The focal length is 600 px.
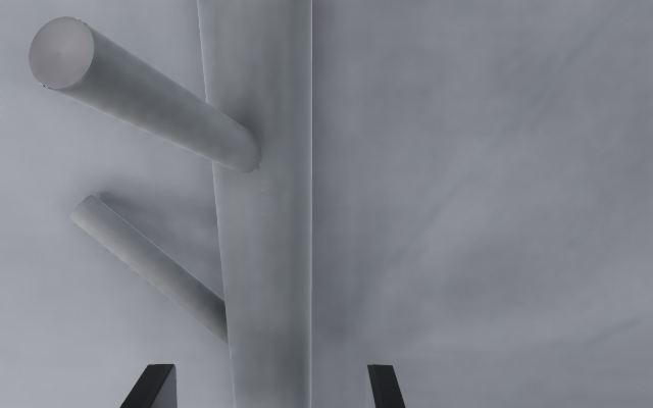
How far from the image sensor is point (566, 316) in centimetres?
17.9

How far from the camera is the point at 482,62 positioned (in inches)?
5.20

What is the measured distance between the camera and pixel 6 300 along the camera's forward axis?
0.167 metres

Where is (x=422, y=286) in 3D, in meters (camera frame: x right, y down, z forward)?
(0.027, 0.023, 0.170)

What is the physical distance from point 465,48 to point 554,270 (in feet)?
0.242

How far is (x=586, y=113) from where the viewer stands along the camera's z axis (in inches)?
5.52

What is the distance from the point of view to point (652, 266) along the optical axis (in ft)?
0.555

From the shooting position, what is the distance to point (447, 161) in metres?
0.146

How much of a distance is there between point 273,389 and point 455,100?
0.259 feet

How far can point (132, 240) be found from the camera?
0.141 m

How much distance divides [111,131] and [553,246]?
11.8cm

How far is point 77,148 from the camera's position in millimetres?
141

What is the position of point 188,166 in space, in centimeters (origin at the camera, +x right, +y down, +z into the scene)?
(-3.3, -0.9, 14.5)

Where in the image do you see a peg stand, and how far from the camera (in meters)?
(82, 65), 0.059 meters

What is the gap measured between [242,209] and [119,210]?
5.1 centimetres

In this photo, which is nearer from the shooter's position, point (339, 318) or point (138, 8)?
point (138, 8)

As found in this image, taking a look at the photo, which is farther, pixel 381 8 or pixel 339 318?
pixel 339 318

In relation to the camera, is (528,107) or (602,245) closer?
(528,107)
